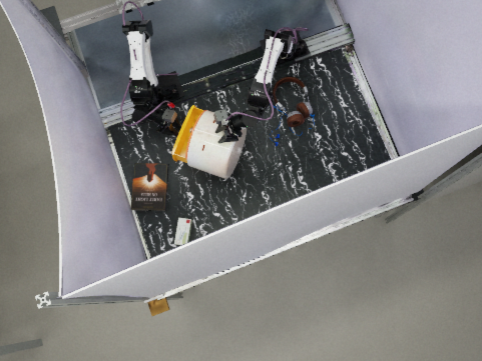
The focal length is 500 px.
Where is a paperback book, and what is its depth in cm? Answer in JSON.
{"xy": [154, 176], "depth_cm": 212.4}
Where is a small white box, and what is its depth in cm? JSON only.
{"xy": [182, 222], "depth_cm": 206.7}
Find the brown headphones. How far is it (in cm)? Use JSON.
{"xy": [299, 115], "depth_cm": 212.0}
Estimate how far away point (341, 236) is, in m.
2.846
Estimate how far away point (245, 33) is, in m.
2.276
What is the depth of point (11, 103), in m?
3.019
